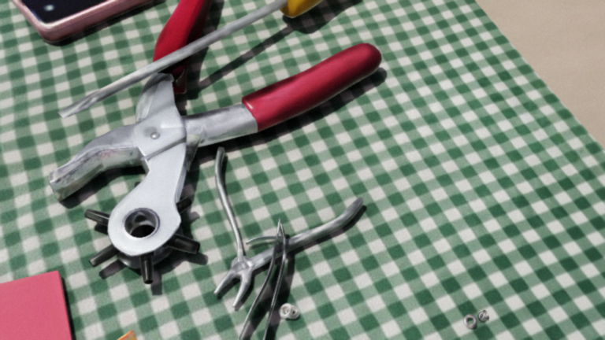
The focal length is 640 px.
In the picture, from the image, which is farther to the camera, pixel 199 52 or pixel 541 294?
pixel 199 52

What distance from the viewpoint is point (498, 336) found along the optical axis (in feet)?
1.056

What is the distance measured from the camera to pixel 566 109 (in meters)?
0.416

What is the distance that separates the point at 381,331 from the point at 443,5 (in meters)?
0.257

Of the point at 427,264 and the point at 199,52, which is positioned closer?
the point at 427,264

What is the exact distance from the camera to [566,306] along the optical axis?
0.334 m

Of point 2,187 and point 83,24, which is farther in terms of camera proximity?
point 83,24

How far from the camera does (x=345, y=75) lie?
1.290ft

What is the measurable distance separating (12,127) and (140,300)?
13.7cm

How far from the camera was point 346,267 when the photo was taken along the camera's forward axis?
0.337m

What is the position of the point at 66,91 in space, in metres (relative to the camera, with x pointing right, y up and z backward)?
(-0.145, 0.048, -0.392)

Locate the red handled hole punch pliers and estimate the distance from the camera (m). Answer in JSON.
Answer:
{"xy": [148, 201], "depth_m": 0.331}

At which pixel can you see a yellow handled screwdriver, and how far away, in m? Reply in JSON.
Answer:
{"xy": [292, 9], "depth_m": 0.424}

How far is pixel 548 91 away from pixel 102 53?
11.56 inches

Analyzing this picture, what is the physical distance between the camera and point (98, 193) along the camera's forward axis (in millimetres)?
352

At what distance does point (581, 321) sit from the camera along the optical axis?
0.330m

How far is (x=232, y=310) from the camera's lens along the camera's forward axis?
1.046ft

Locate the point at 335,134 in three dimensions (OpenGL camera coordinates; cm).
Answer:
(2.0, 2.1, -38.9)

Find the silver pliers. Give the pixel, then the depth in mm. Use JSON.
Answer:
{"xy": [237, 269], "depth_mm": 325}

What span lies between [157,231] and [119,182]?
5.2cm
